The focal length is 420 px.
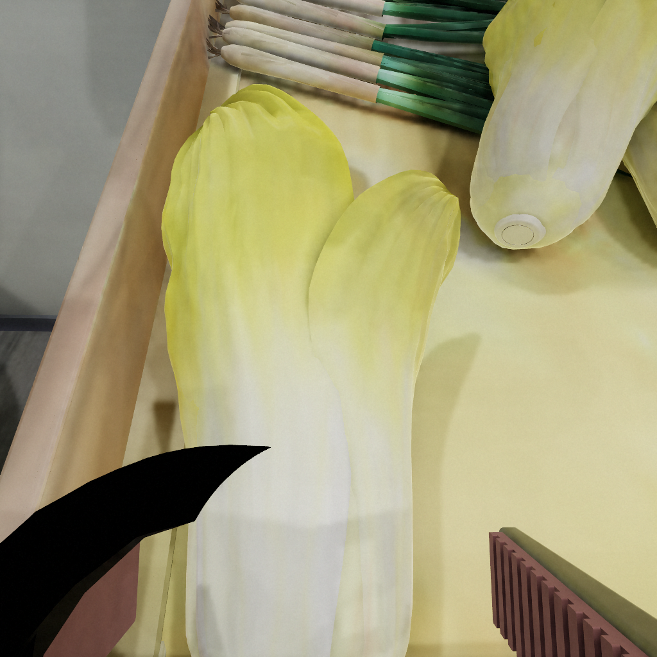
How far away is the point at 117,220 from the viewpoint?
18.9 cm

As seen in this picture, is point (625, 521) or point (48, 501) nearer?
point (48, 501)

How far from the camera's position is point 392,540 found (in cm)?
12.3

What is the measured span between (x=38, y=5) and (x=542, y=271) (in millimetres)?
693

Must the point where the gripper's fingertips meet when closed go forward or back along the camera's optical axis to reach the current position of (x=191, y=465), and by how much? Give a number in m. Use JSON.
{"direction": "back", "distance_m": 0.094}

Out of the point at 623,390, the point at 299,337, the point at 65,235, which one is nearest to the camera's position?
the point at 299,337

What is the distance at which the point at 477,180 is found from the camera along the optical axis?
23.6cm

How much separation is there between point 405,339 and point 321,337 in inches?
1.45

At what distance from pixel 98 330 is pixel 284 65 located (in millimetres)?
266

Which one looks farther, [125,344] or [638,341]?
[638,341]

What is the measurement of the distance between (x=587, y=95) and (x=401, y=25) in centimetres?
19.9

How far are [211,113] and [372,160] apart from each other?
0.18m

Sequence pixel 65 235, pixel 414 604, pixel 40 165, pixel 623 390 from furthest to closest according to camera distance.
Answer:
pixel 65 235, pixel 40 165, pixel 623 390, pixel 414 604

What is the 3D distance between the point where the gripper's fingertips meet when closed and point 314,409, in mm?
37

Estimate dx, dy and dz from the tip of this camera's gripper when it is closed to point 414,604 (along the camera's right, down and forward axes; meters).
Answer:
(0.038, 0.052, 0.059)

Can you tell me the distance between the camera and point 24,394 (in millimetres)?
901

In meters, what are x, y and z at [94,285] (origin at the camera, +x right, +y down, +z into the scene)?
(-0.094, -0.017, 0.171)

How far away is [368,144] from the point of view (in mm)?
315

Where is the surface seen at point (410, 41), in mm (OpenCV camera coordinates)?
(76, -267, 394)

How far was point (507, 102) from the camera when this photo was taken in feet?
0.76

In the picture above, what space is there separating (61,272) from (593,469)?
0.99m

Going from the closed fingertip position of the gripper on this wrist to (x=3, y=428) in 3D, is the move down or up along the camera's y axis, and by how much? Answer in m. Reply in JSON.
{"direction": "down", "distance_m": 0.141}

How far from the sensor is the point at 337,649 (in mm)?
110

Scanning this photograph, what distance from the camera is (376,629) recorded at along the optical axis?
4.49 inches

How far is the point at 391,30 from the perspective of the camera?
13.73 inches

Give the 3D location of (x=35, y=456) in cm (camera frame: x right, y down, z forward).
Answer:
(-9.4, 4.1, 13.6)
